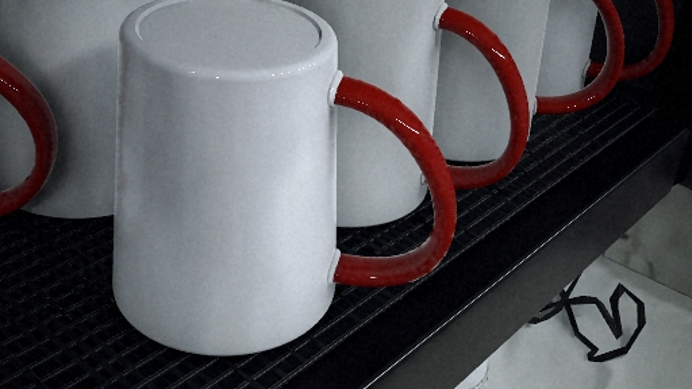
**Question:** Estimate the camera's range to the mug near (x=184, y=238). [mm]
**Answer:** 263

**Question:** How far into the scene is the point at (x=573, y=41), counting from the camera? [mm]
**Answer:** 470

**Question:** Estimate how far the point at (x=669, y=351) lies from the point at (x=656, y=185) in the physical scene. [mm]
**Answer:** 912

**Question:** Find the distance between the point at (x=669, y=351) and the camera. [mm]
**Answer:** 1293

**Question:** Find the distance between the point at (x=315, y=281) and the camera. [mm]
**Answer:** 293

